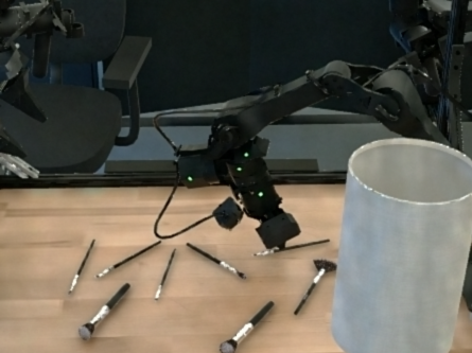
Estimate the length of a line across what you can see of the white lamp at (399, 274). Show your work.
Real size ≈ 15.2 cm
Edges: (337, 268), (463, 282)
Size in pixels = √((463 - 337)² + (282 - 268)²) = 127 px
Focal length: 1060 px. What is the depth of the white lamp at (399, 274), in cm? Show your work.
Depth = focal length × real size / size in pixels = 1060 × 15.2 / 127 = 126.9 cm
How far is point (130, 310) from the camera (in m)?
1.662
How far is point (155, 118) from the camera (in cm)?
162.8
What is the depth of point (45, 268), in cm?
174.6
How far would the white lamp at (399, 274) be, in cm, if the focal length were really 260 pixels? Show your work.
Depth = focal length × real size / size in pixels = 260 × 15.2 / 127 = 31.1 cm
